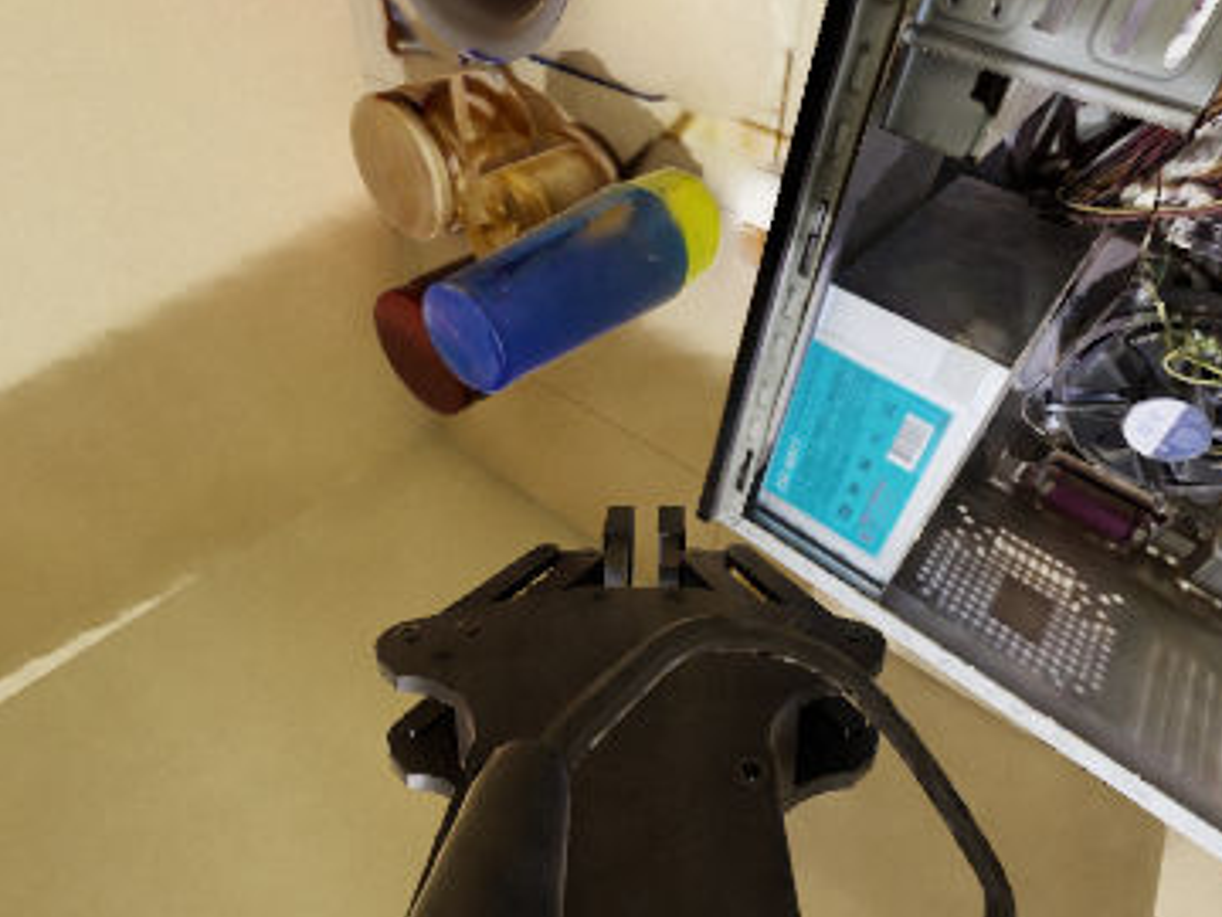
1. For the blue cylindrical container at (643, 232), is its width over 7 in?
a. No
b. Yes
a
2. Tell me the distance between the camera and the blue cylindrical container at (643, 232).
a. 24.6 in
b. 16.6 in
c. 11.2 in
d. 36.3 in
b
